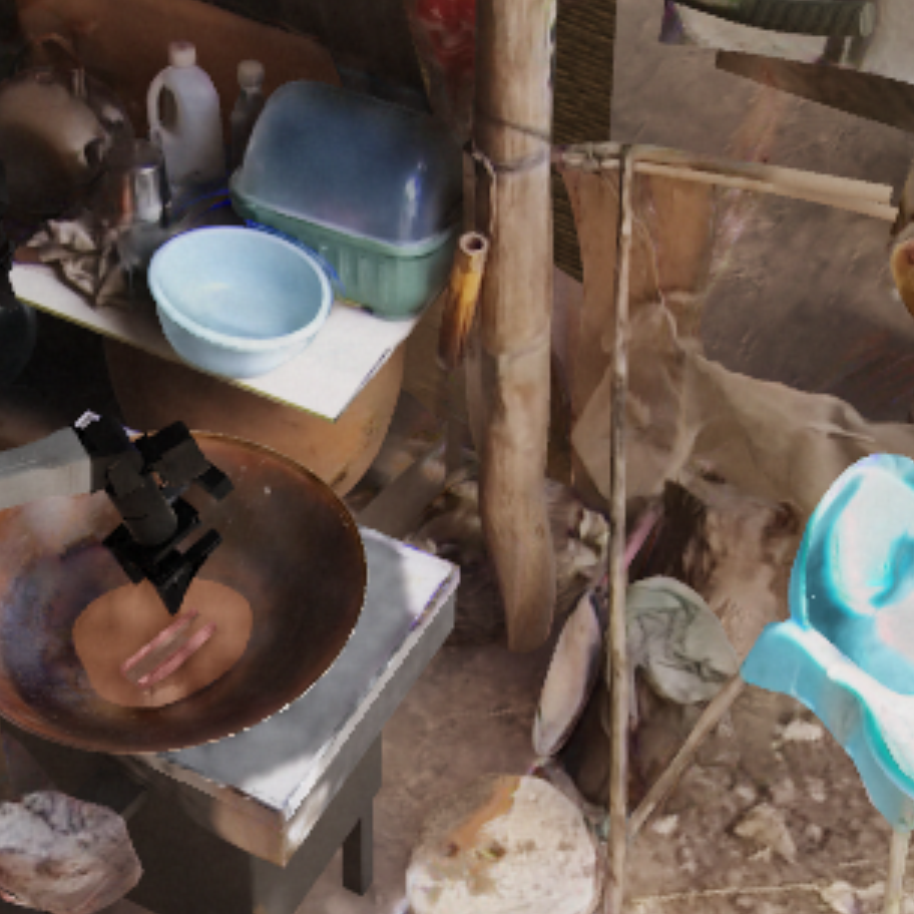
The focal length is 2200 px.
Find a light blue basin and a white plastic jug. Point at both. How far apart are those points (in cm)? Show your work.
Light blue basin: pixel (233, 305), depth: about 321.7 cm
White plastic jug: pixel (202, 160), depth: about 338.1 cm
Offset in the image plane: about 23.9 cm
Depth offset = 338.1 - 321.7 = 16.4 cm
Distance = sqrt(offset in the image plane^2 + depth offset^2) = sqrt(23.9^2 + 16.4^2) = 29.0 cm
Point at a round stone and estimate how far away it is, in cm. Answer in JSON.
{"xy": [542, 852], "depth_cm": 340.1}
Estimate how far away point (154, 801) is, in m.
2.866
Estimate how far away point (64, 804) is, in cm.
280.7
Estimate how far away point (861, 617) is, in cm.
318.3
